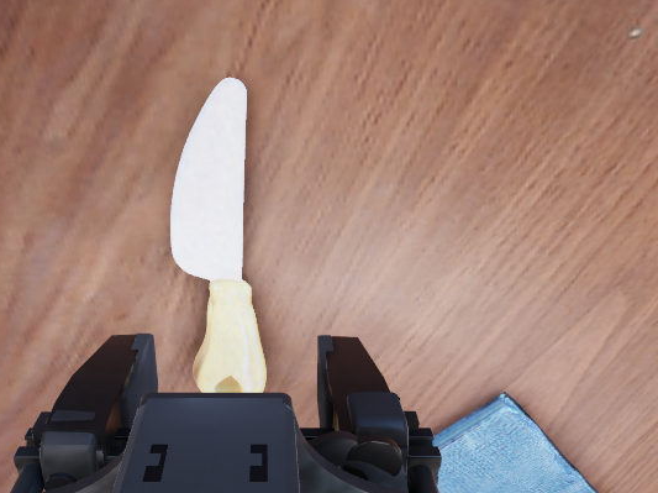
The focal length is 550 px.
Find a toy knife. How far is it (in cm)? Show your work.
Pixel: (216, 210)
Edge pixels: (171, 240), (243, 235)
Size in the image = sqrt((243 - 171)^2 + (240 - 235)^2) = 72 px
Real size: about 2.6 cm
Depth = focal length * real size / size in the image = 550 * 2.6 / 72 = 19.9 cm
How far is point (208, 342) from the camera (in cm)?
21.2
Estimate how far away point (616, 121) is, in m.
0.188
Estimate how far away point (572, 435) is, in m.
0.243
